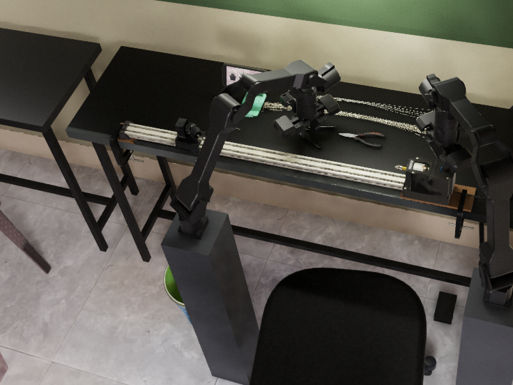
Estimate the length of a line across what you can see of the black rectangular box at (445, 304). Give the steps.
Physical size ≈ 10.6 cm
Edges: (442, 322), (448, 293)
Apparent size = √((448 − 442)² + (322 − 293)²) = 30 px
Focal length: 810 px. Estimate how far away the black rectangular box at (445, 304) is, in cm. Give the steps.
Distance = focal length × physical size ÷ apparent size = 810 × 10.6 ÷ 30 = 286.2 cm
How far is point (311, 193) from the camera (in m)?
3.04
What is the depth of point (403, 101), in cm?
239.2
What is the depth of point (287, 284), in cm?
241.4
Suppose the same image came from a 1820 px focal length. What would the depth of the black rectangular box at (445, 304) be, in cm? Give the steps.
Distance = focal length × physical size ÷ apparent size = 1820 × 10.6 ÷ 30 = 643.1 cm
